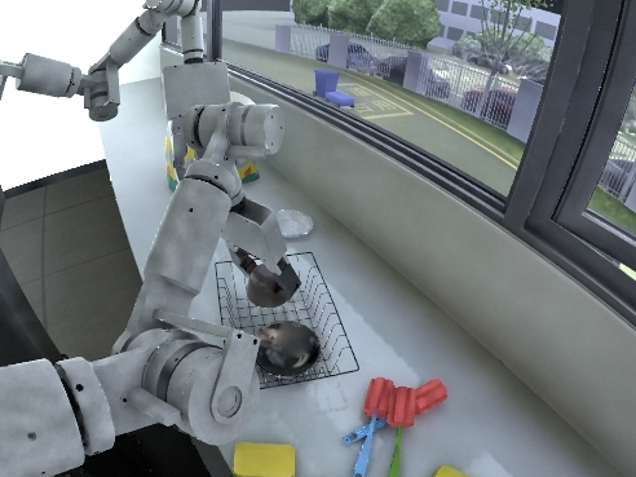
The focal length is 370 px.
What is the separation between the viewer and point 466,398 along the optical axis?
71.8 cm

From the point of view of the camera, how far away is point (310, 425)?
65.6 cm

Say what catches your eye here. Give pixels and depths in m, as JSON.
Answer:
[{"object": "red brush", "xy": [375, 394], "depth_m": 0.674}]

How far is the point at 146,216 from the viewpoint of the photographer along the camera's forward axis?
116.9 cm

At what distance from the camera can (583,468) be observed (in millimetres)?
550

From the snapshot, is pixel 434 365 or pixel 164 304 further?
pixel 434 365

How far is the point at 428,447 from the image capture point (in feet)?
2.05

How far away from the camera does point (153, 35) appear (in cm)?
75.4

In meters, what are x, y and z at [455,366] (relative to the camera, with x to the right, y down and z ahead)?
(0.325, 0.301, 0.790)

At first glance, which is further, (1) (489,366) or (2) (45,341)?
(1) (489,366)

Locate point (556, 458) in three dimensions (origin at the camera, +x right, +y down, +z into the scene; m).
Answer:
(0.521, 0.478, 0.581)

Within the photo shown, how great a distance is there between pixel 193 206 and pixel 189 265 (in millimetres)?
67

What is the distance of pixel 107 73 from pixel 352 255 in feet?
2.85

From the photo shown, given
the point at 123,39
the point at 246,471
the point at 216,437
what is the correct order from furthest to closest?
the point at 123,39, the point at 246,471, the point at 216,437

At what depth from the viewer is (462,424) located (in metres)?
0.67

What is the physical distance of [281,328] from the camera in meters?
0.82

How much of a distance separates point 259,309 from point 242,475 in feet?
1.40

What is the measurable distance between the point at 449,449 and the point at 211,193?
647mm
